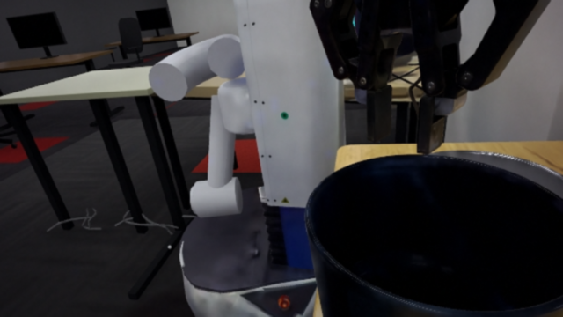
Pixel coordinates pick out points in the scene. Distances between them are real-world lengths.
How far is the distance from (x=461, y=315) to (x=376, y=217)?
0.076 m

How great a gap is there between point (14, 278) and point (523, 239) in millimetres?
2014

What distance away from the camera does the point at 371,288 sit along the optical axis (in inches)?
2.90

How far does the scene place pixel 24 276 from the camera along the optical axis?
1.511m

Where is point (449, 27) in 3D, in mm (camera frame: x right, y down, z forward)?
(97, -76, 185)

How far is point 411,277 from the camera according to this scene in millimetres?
148

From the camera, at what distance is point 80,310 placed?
129.4 centimetres

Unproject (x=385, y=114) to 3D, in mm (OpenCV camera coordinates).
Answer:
(74, -32, 226)

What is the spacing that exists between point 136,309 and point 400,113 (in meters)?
1.260

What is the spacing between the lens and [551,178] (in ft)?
0.792

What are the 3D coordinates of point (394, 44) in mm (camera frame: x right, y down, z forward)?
(74, -74, 208)

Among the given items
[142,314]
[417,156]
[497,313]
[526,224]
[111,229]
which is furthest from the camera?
[111,229]

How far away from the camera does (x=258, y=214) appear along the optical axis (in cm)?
116.4

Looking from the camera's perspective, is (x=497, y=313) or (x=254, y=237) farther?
(x=254, y=237)

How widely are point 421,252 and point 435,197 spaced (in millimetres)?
29

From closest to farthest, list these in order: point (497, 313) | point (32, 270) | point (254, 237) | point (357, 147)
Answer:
point (497, 313)
point (357, 147)
point (254, 237)
point (32, 270)

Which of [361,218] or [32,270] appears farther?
[32,270]

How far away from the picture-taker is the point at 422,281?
0.480 ft

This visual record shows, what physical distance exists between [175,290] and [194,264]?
0.477 meters

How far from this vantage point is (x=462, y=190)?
0.126m

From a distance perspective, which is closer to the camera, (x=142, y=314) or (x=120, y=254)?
(x=142, y=314)

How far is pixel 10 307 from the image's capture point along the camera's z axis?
134.6 centimetres
